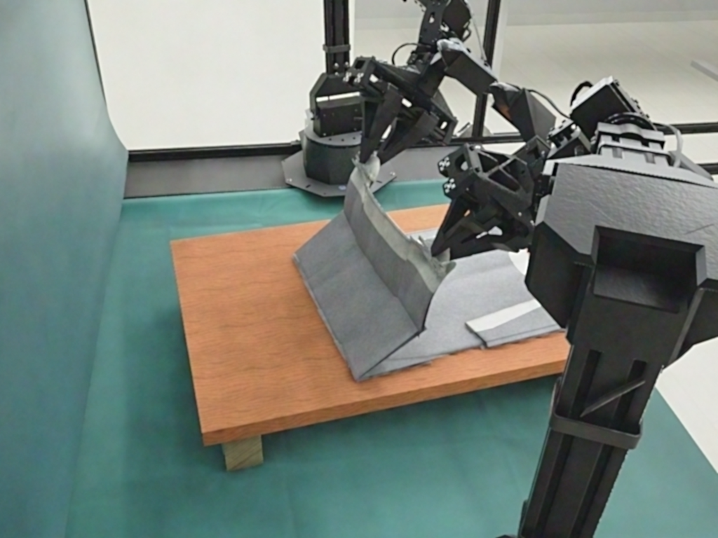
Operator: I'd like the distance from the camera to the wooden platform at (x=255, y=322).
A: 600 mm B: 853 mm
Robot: B
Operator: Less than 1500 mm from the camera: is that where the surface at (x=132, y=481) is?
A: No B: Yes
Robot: B
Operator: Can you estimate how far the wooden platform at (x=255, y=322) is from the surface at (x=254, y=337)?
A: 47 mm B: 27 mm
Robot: B
